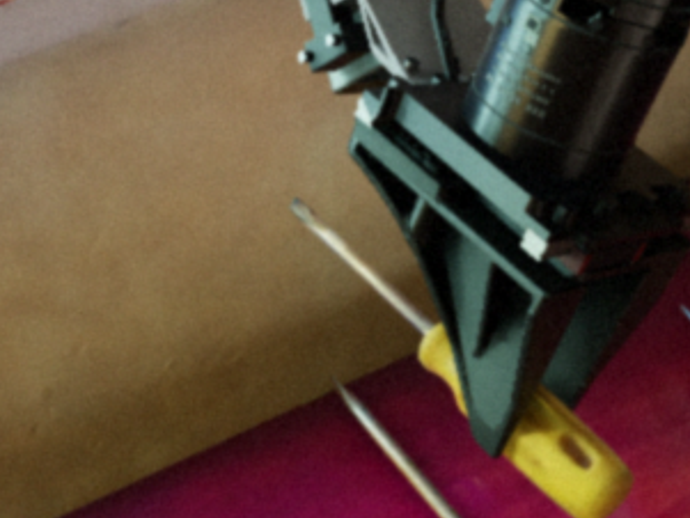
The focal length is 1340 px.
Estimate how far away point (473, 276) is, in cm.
45.5
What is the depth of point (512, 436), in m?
0.461
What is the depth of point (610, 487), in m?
0.442
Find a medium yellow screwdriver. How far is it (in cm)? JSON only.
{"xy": [553, 457], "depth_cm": 44.9}
